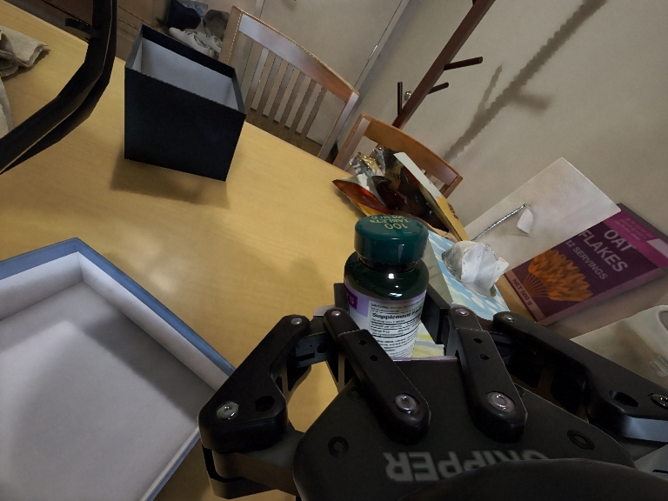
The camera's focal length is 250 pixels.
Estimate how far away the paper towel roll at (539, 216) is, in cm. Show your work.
Actual size ≈ 13.8 cm
Opposite edges: (518, 188), (559, 243)
Apparent size = sqrt((559 - 518)^2 + (243 - 188)^2) = 69 px
Distance = focal length * actual size / apparent size = 250 * 13.8 / 69 = 50.0 cm
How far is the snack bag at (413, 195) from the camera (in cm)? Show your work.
Actual size ≈ 8.2 cm
Opposite edges: (399, 210), (429, 180)
Apparent size = sqrt((429 - 399)^2 + (210 - 180)^2) = 42 px
Distance = focal length * actual size / apparent size = 250 * 8.2 / 42 = 48.8 cm
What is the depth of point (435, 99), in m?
1.442
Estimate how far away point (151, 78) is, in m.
0.262
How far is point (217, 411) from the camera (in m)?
0.070
